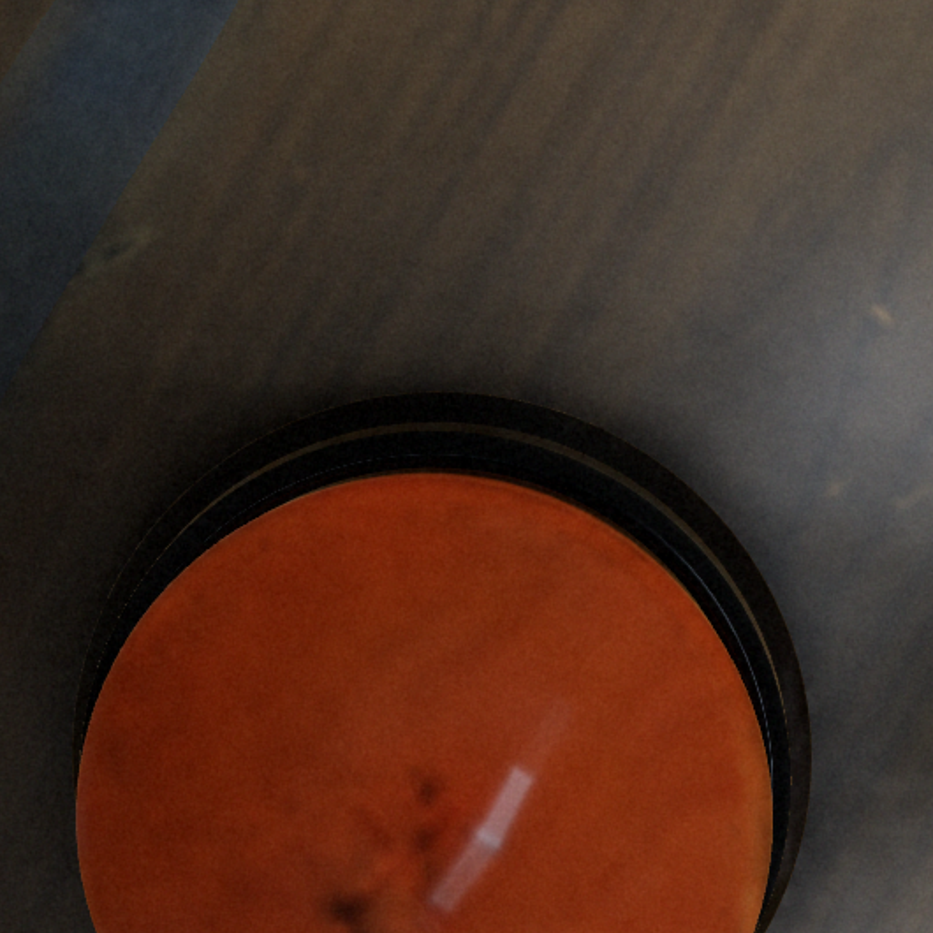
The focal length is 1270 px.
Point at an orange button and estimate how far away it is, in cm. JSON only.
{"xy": [317, 675], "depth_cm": 12.0}
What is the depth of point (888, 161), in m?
0.156
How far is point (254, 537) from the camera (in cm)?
12.5
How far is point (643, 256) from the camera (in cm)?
15.7
